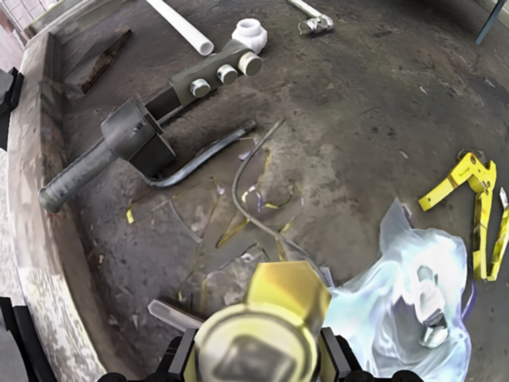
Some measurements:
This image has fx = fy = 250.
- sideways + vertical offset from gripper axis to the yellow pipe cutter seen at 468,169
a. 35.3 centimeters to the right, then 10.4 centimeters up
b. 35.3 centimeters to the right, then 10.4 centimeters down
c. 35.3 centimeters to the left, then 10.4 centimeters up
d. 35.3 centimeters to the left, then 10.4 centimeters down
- a
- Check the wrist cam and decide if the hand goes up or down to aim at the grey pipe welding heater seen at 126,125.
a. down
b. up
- b
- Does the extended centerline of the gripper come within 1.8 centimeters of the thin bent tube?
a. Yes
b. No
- b
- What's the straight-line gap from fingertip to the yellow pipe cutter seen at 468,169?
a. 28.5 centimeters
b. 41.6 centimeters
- b
